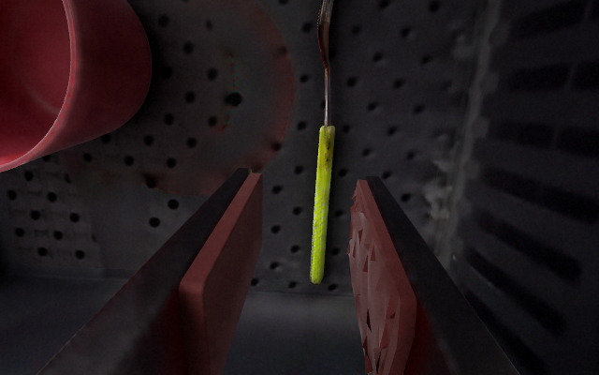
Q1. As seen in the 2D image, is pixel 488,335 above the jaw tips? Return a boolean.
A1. False.

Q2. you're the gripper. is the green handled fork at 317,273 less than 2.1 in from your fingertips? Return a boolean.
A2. False

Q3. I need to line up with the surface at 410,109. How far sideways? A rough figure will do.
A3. 6 cm to the right.

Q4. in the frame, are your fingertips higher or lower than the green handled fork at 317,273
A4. Higher.

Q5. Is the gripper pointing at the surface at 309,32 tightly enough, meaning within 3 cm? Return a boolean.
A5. False

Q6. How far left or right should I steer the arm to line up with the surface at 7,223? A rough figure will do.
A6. 20 cm to the left.

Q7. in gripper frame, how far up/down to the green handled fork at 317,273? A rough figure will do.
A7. 8 cm down.

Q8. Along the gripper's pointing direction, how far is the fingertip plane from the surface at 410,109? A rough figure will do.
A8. 11 cm.

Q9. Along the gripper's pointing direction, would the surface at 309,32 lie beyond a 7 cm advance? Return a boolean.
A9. True

